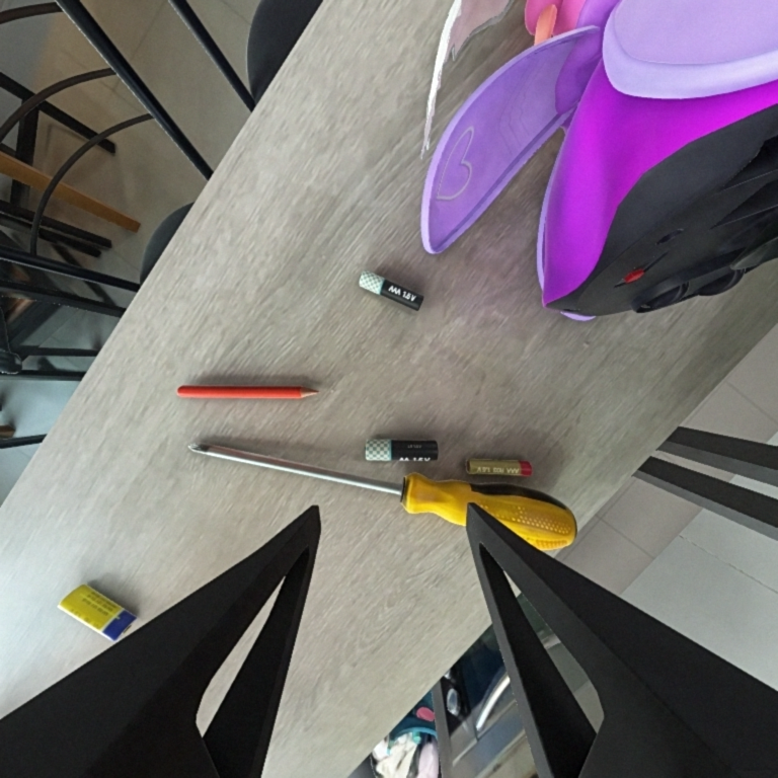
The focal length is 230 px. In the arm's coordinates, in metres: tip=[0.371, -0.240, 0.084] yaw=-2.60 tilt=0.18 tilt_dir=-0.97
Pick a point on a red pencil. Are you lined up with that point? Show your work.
Red pencil: at (283, 393)
Where the gripper would land: (392, 456)
Error right in the picture ≈ -0.075 m
Error up in the picture ≈ 0.048 m
Picture right, in the arm's axes = (cos(yaw), sin(yaw)) = (cos(-2.60), sin(-2.60)) = (-0.857, -0.516)
Picture up, in the arm's axes = (-sin(yaw), cos(yaw)) = (0.516, -0.857)
Move = error right · picture right + error up · picture up = -0.075 · (-0.857, -0.516) + 0.048 · (0.516, -0.857) = (0.089, -0.002) m
Target = tip + move = (0.371, -0.240) + (0.089, -0.002) = (0.460, -0.242) m
Distance to move = √(0.089² + (-0.002)²) = 0.089 m
Lined up (within 0.02 m)? 0.089 ≥ 0.02, so no
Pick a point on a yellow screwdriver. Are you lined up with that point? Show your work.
Yellow screwdriver: at (544, 517)
Where the gripper would land: (392, 456)
Error right in the picture ≈ 0.091 m
Error up in the picture ≈ -0.025 m
Picture right, in the arm's axes = (cos(yaw), sin(yaw)) = (cos(-2.60), sin(-2.60)) = (-0.857, -0.516)
Picture up, in the arm's axes = (-sin(yaw), cos(yaw)) = (0.516, -0.857)
Move = error right · picture right + error up · picture up = 0.091 · (-0.857, -0.516) + (-0.025) · (0.516, -0.857) = (-0.091, -0.026) m
Target = tip + move = (0.371, -0.240) + (-0.091, -0.026) = (0.280, -0.266) m
Distance to move = √((-0.091)² + (-0.026)²) = 0.095 m
Lined up (within 0.02 m)? 0.095 ≥ 0.02, so no
